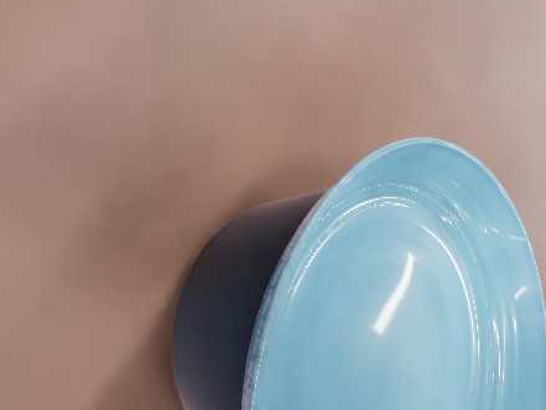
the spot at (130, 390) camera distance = 16.8 cm.
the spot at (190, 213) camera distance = 19.6 cm.
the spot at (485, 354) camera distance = 20.9 cm.
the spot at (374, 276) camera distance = 15.6 cm.
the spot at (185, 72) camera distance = 20.1 cm.
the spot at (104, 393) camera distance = 16.1 cm.
